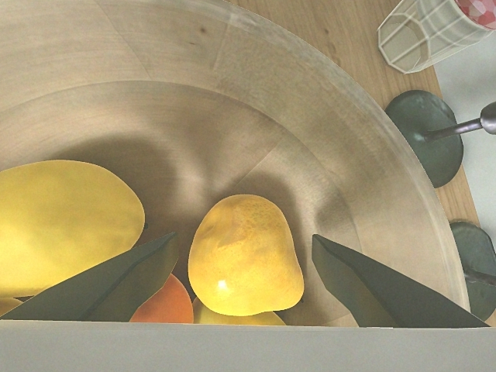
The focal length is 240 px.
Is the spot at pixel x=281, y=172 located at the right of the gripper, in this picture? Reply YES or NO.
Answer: YES
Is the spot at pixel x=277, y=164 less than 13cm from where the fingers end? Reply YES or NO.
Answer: YES
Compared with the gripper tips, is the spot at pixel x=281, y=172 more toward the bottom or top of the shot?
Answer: The spot at pixel x=281, y=172 is nearer the top of the shot than the gripper tips.
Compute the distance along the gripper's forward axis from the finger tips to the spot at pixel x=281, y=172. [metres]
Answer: The spot at pixel x=281, y=172 is 0.024m ahead.
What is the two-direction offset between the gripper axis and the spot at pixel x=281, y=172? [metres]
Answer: Go 0.026m right and 0.048m up.
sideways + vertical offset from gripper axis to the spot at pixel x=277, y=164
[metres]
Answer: Move the gripper 0.023m right and 0.054m up.
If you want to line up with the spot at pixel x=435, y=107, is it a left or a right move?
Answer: Confirmed: right.
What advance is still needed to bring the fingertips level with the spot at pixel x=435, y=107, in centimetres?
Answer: About 14.0cm along the axis.
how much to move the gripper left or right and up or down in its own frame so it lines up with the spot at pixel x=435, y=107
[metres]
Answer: Shift 0.225m right and 0.124m up.
